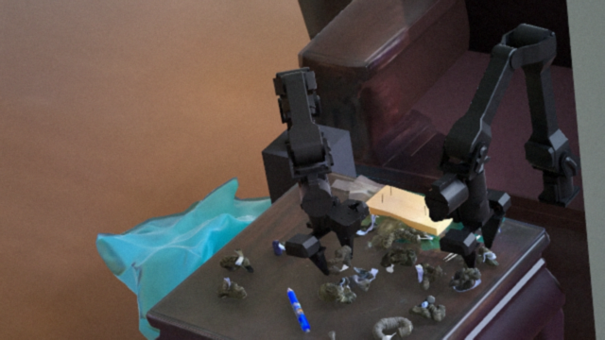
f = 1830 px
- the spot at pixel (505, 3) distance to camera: 14.8 ft.
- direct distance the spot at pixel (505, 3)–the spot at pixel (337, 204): 3.9 ft.
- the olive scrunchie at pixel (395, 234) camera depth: 11.9 ft.
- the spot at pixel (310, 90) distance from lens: 12.0 ft.
